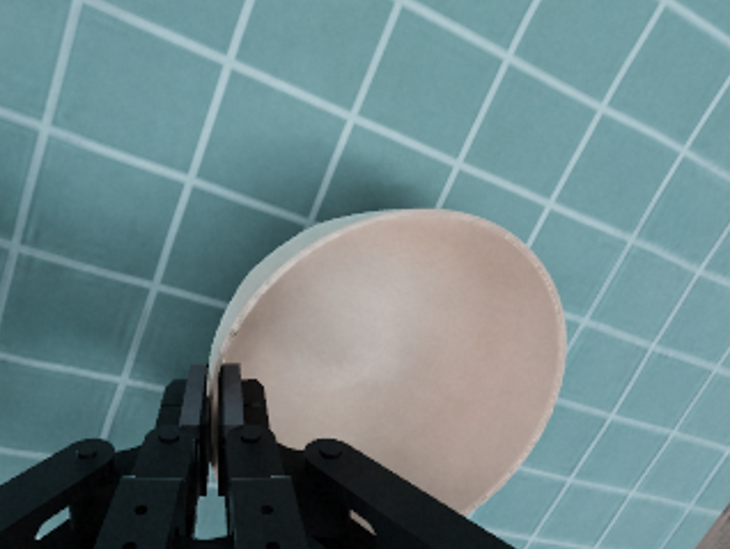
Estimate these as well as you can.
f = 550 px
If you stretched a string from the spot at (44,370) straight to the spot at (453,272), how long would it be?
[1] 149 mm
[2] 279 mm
1
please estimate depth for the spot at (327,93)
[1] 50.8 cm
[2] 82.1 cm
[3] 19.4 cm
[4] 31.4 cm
3
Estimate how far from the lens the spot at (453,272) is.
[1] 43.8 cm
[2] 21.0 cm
2
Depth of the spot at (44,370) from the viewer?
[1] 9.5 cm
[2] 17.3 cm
2
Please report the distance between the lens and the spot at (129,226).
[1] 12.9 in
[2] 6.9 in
2
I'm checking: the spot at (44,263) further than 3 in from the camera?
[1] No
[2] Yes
2
